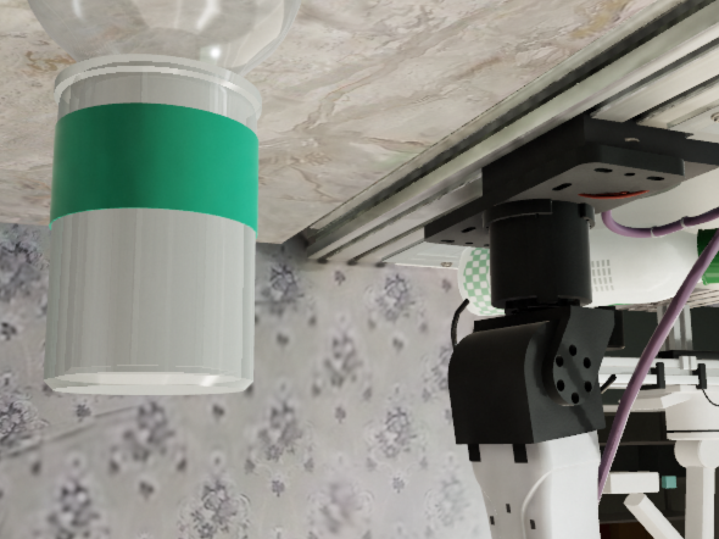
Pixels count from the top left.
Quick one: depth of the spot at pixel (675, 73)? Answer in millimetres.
420 millimetres
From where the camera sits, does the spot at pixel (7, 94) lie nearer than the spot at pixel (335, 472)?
yes
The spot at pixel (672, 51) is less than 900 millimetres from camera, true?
yes
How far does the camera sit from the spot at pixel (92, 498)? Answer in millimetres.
732 millimetres
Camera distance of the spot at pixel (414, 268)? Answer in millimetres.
883 millimetres
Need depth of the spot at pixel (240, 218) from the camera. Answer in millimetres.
148 millimetres
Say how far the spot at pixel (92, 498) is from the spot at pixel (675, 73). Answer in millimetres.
557 millimetres
